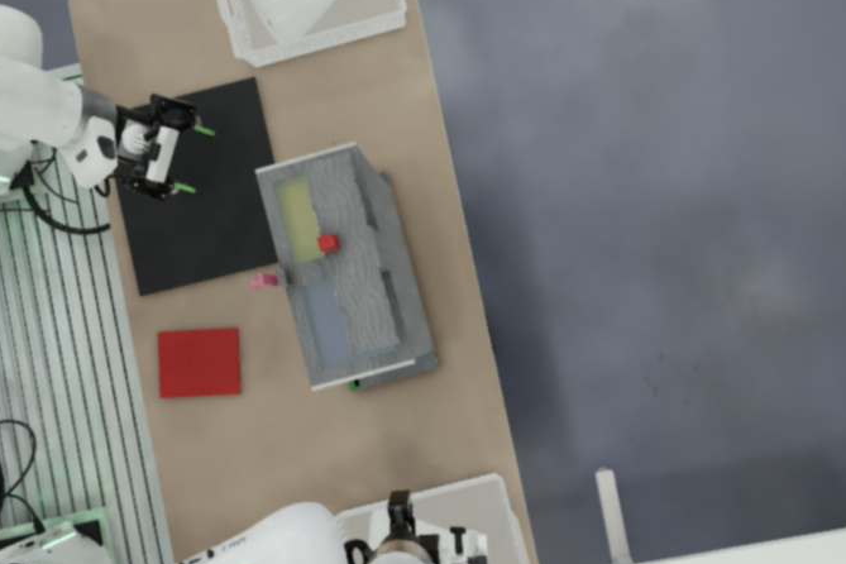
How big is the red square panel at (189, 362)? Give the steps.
Actual size ≈ 13.7 cm
Edge pixels: (159, 364), (238, 360)
Apparent size = √((238 − 159)² + (364 − 360)²) = 79 px
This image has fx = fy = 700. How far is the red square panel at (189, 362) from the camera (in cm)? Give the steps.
Depth = focal length × actual size ÷ apparent size = 700 × 13.7 ÷ 79 = 121.4 cm
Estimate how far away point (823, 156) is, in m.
2.018
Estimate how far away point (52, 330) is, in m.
1.345
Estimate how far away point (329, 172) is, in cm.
80.9
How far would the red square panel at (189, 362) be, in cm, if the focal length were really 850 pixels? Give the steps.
Depth = focal length × actual size ÷ apparent size = 850 × 13.7 ÷ 79 = 147.4 cm
